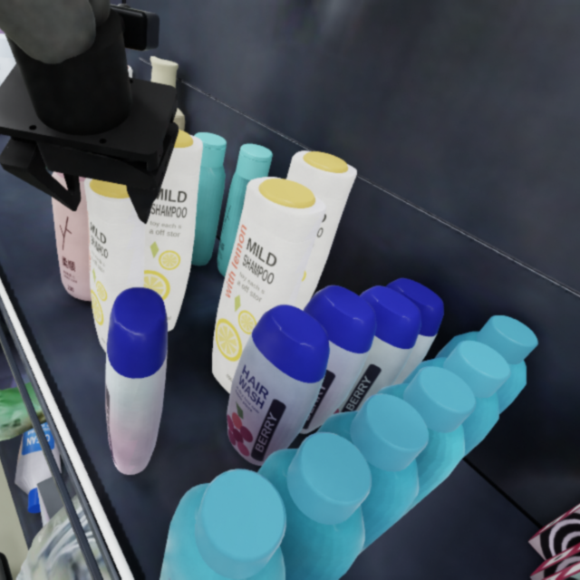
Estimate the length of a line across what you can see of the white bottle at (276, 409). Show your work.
Real size ≈ 6.5 cm
Edge pixels: (231, 387), (304, 424)
Apparent size = √((304 − 231)² + (424 − 387)²) = 82 px
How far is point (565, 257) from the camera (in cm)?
28.7
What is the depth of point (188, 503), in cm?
17.7
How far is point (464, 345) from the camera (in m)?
0.27
